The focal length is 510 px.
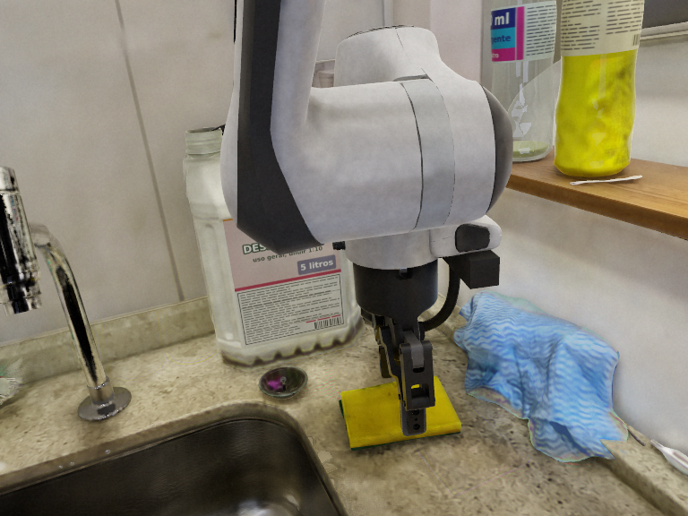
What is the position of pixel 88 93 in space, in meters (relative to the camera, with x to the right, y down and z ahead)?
(-0.287, -0.185, 0.577)

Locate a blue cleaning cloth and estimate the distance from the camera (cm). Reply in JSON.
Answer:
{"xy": [506, 337], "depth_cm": 53.9}

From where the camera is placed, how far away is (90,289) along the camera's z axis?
64.6 cm

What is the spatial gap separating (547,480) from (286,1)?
432 mm

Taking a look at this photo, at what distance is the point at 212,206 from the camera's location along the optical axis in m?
0.54

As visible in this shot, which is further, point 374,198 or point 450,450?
point 450,450

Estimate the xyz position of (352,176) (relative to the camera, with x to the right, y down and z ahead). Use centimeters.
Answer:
(0.5, -4.5, 28.3)

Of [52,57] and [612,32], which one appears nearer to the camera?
[612,32]

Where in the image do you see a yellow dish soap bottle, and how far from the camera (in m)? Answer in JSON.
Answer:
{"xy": [595, 78], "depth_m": 0.427}

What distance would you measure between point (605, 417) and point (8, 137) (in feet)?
2.21

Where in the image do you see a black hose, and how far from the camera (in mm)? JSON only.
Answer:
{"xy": [435, 321], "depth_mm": 617}

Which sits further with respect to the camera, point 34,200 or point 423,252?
point 34,200

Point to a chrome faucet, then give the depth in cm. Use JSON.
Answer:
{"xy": [17, 290], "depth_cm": 36.7}

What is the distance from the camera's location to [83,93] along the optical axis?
0.57 m

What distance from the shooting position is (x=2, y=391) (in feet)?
1.85

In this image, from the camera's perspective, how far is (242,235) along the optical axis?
1.831 feet

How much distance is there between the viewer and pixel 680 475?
41.5cm

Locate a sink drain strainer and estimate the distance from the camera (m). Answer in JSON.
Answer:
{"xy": [290, 385], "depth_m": 0.596}

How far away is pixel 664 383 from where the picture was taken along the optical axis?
426 millimetres

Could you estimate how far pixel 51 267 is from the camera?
19.71 inches

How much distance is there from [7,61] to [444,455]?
0.60 meters

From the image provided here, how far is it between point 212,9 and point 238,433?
19.41 inches
